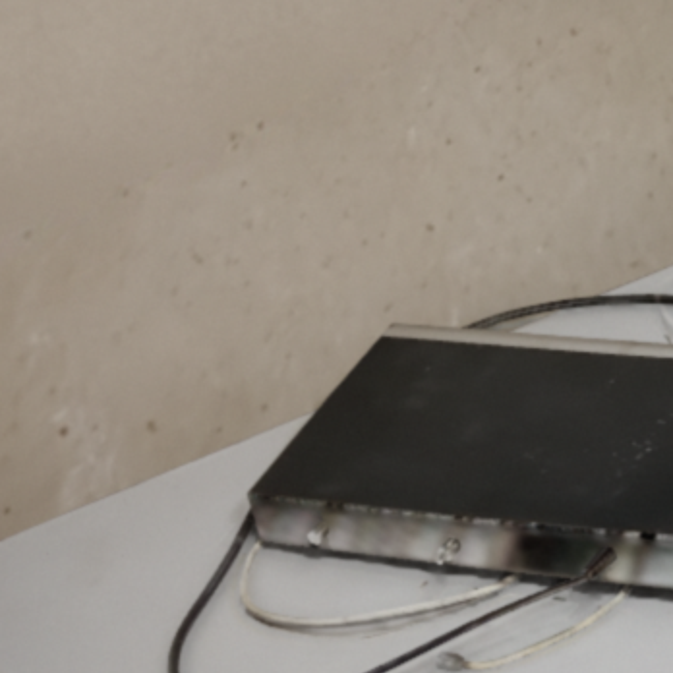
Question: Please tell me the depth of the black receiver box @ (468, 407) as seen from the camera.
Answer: Maybe 3.7 feet.

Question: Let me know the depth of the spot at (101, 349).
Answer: Looks like 4.0 feet.

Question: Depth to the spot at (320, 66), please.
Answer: 4.0 feet from the camera.

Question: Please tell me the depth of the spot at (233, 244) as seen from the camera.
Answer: It's 4.1 feet away.

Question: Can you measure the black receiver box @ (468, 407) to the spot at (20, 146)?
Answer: Looks like 1.0 feet.

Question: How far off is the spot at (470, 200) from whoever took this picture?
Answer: Estimated at 4.3 feet.

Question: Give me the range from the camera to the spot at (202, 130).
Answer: The camera is 3.9 feet from the spot at (202, 130).

